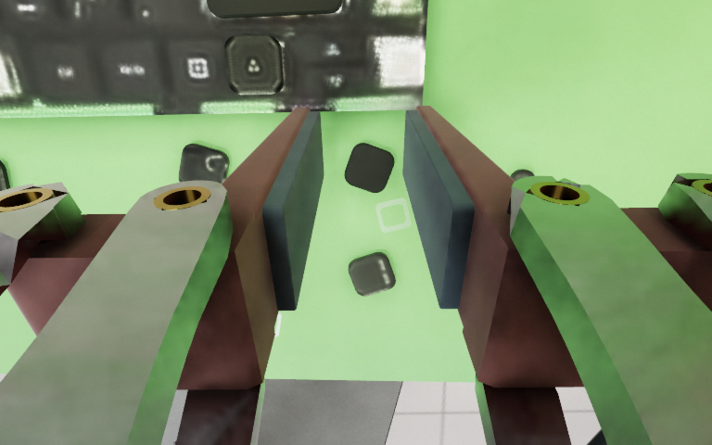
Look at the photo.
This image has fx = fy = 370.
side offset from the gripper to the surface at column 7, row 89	11.2 cm left.
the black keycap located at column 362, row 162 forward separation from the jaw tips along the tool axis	1.6 cm.
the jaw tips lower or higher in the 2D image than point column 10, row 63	Lower.
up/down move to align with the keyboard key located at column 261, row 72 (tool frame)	1.7 cm up.
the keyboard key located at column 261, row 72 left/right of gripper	Left.
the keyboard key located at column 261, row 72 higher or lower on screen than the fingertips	Higher.
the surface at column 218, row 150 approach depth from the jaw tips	1.8 cm.
